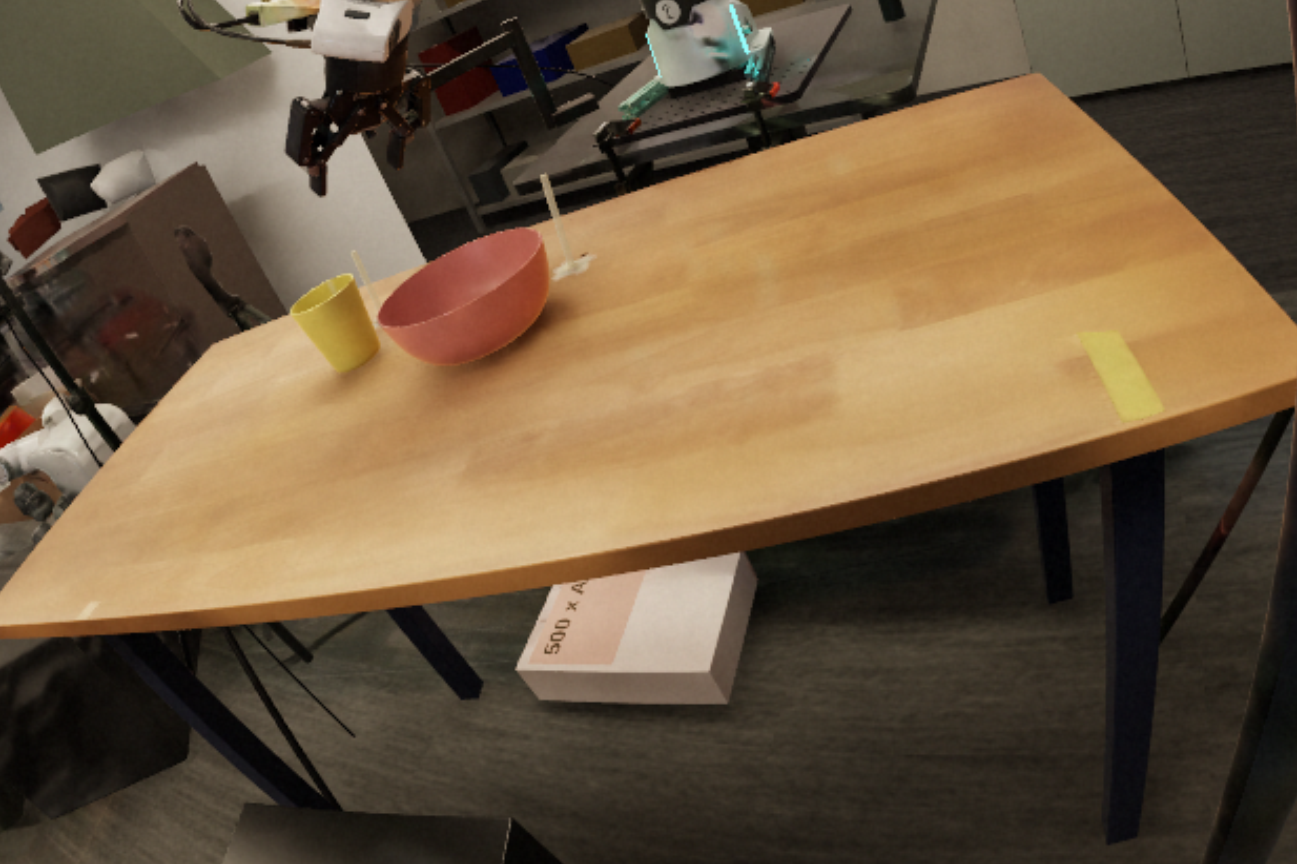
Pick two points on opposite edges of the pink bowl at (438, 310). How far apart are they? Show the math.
Physical size ≈ 15.3 cm
Edges: (393, 341), (548, 264)
Size in pixels = √((548 - 393)² + (341 - 264)²) = 173 px
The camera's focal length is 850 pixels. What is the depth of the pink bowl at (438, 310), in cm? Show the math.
Depth = focal length × physical size / size in pixels = 850 × 15.3 / 173 = 75.2 cm
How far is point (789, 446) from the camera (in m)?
0.483
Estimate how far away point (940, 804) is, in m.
0.945
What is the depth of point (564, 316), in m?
0.758
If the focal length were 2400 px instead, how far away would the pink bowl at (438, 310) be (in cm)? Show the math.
Depth = focal length × physical size / size in pixels = 2400 × 15.3 / 173 = 212.3 cm
